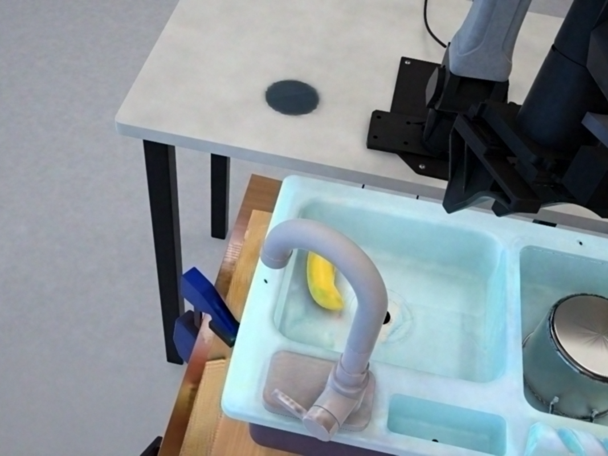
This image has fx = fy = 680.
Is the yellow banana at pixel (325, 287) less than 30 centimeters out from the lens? no
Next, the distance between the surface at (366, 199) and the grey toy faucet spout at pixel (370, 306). approx. 27.2 centimeters
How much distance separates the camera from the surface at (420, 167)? approx. 86.0 centimeters
